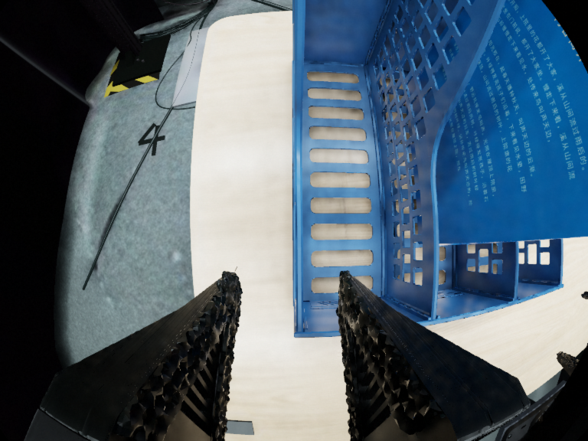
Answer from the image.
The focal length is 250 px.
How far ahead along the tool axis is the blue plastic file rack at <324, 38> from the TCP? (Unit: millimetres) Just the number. 189
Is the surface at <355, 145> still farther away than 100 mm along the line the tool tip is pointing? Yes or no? Yes
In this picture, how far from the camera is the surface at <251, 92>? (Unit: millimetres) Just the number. 240
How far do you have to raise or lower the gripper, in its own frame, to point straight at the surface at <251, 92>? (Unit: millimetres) 78 up
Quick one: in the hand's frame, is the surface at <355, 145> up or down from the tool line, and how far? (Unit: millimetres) 26 up
